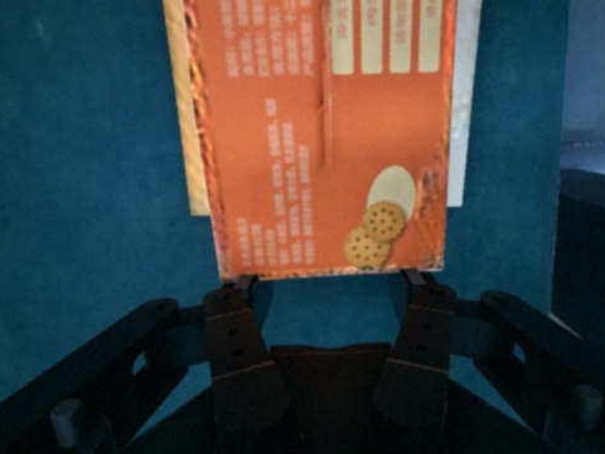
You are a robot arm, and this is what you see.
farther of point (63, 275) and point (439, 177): point (63, 275)
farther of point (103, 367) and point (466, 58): point (466, 58)
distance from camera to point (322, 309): 20.8 cm
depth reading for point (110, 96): 18.1 cm
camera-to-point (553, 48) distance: 15.7 cm
